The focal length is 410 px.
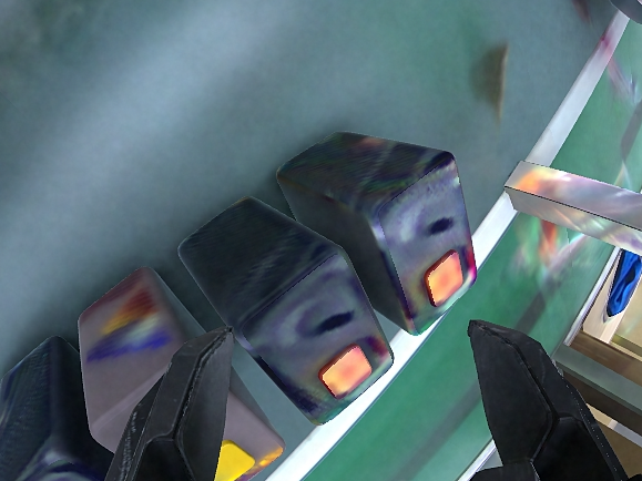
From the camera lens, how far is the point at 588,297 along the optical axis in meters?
0.664

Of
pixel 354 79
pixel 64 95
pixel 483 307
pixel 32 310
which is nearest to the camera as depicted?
pixel 64 95

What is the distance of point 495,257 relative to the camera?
15.90 inches

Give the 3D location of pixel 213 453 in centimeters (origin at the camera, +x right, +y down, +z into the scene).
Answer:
(-2.6, 5.2, 8.7)

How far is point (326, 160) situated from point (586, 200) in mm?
241

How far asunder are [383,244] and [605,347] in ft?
2.361

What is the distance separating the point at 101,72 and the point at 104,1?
36 millimetres

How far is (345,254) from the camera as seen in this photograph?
16.2 centimetres

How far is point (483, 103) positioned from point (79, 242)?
319mm

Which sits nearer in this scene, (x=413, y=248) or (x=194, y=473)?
(x=194, y=473)

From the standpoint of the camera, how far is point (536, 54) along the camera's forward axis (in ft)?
1.114

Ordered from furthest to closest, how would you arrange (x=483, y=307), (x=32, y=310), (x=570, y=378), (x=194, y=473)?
1. (x=570, y=378)
2. (x=483, y=307)
3. (x=32, y=310)
4. (x=194, y=473)

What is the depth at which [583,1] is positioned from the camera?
0.368 meters

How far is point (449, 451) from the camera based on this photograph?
526 mm

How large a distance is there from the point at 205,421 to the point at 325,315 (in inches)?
3.45

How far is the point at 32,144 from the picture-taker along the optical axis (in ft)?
0.519

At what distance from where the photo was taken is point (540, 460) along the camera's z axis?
0.071 m

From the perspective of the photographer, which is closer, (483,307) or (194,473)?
(194,473)

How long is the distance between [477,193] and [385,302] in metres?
0.192

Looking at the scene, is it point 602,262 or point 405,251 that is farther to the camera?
point 602,262

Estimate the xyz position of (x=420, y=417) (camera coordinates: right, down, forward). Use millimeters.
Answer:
(116, 206, 433)

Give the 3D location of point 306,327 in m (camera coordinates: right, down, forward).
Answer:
(-0.006, 0.035, 0.163)

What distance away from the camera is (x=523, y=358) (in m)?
0.084
